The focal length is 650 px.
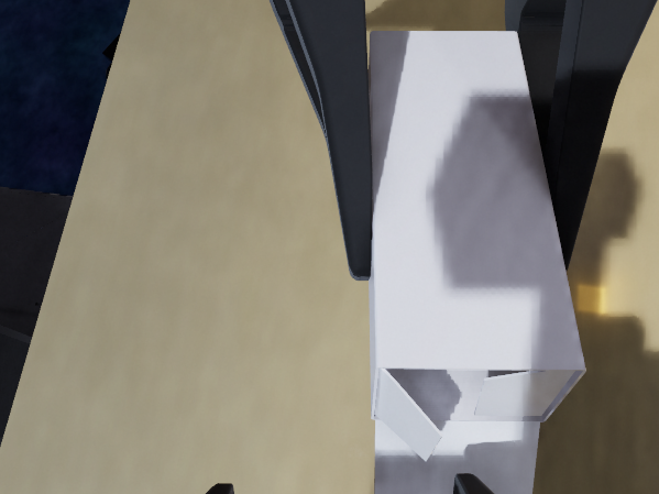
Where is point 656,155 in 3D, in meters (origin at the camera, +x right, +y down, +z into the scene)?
(0.141, -0.039, 0.279)

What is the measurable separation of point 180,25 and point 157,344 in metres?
0.150

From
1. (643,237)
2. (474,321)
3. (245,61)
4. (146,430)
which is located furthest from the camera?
(245,61)

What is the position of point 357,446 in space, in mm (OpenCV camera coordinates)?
(10, 75, 244)

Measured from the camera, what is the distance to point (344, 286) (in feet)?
0.865

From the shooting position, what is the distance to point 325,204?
27.5 cm

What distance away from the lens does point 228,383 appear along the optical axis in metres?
0.252

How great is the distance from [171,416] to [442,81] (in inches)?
7.00

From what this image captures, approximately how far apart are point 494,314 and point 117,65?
25.3cm

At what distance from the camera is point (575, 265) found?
0.868 ft

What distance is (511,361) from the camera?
0.308ft

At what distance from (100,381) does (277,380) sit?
0.228ft

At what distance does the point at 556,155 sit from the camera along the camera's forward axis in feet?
0.359

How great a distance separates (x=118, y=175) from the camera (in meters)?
0.281

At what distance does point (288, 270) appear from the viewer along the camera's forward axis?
266 mm

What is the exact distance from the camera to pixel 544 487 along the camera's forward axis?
0.782 ft

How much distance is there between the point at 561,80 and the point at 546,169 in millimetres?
15

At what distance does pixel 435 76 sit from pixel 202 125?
180mm

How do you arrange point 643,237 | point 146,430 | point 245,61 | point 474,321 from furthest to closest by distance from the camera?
1. point 245,61
2. point 643,237
3. point 146,430
4. point 474,321

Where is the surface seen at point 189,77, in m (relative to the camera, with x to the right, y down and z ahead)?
(-0.064, -0.077, 0.295)

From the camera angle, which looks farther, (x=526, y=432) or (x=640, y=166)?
(x=640, y=166)

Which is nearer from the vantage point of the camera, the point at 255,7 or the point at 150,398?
the point at 150,398

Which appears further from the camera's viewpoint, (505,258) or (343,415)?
(343,415)
